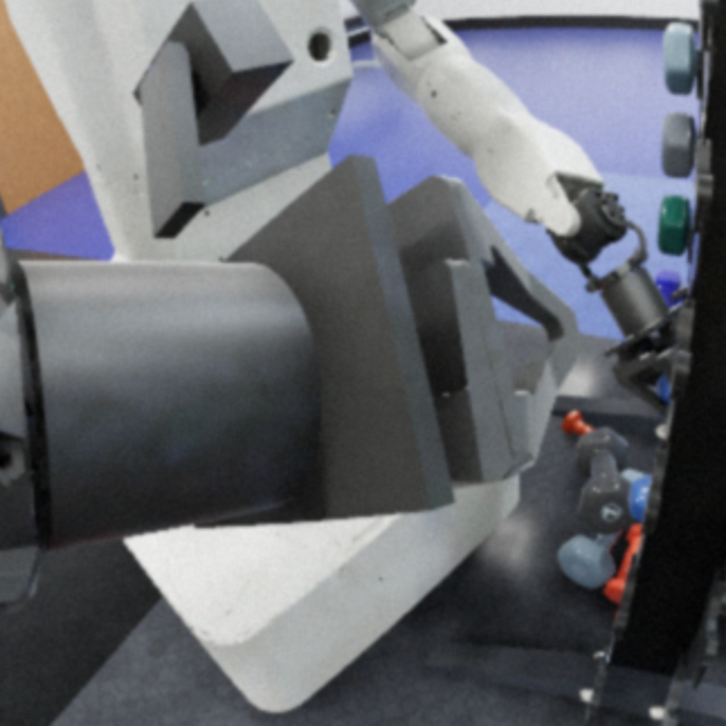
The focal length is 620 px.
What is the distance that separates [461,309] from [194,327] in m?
0.052

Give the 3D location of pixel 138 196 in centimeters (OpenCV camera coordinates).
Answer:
(-19.4, -14.2, 50.2)

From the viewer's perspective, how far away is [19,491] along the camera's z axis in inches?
3.32

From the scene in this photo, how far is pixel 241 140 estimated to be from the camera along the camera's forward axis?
0.463 meters

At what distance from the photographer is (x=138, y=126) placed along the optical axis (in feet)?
1.399

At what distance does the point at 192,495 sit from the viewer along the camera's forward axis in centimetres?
11.0

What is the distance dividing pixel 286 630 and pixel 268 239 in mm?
575

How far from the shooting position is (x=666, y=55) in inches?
22.25

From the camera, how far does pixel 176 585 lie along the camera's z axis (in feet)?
2.112

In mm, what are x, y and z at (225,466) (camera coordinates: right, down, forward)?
(-25, 19, 112)

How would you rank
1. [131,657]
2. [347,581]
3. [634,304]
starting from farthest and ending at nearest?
[131,657] > [347,581] > [634,304]

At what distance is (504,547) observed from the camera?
2.943 feet

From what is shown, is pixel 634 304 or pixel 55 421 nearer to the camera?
pixel 55 421

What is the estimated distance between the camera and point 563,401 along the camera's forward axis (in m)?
1.098

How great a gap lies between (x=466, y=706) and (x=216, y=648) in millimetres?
337

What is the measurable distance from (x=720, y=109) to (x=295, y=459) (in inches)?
16.48
